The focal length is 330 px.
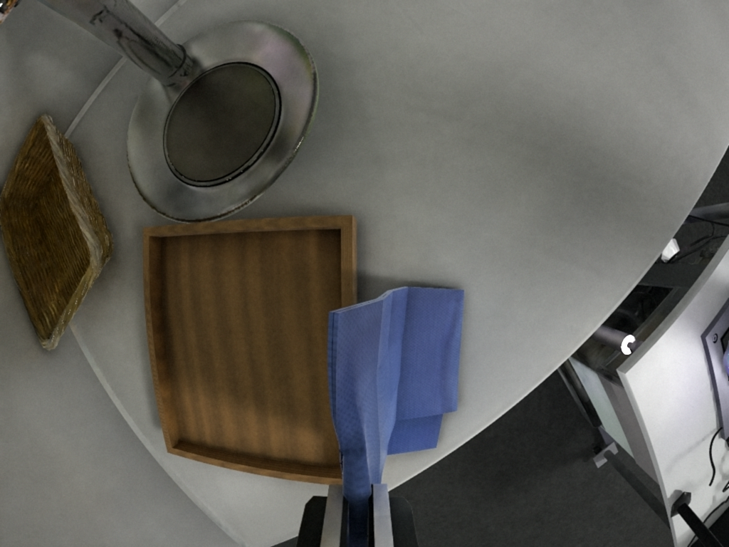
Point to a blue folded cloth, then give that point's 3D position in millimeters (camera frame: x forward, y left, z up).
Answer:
(394, 357), at (207, -19, -53)

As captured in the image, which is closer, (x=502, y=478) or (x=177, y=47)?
(x=177, y=47)

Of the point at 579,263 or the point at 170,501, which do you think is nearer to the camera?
the point at 579,263

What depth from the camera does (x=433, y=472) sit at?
3.840ft

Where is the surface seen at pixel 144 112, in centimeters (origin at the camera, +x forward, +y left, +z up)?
(27.7, 23.7, 17.3)

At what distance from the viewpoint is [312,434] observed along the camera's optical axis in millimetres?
260

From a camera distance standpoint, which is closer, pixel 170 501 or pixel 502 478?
pixel 170 501

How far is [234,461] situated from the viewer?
10.00 inches

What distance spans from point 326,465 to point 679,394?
1.939 ft

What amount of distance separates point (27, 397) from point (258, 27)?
0.438 meters

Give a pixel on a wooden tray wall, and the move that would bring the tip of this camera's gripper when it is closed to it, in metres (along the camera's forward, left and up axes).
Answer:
(300, 221), offset (0.140, 0.044, 0.116)

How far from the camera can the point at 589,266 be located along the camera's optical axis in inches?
9.55

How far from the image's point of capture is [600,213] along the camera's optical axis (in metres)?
0.239

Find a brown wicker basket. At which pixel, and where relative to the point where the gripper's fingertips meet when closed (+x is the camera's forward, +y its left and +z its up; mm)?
(54, 233), offset (200, 396, 130)

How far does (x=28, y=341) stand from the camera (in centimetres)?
22.9

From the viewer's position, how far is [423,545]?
119.0 cm

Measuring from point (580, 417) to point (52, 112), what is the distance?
5.693 ft

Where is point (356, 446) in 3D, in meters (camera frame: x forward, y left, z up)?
(0.096, 0.003, -0.055)

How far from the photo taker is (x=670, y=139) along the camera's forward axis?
0.224 m

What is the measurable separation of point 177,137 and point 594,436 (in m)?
1.667
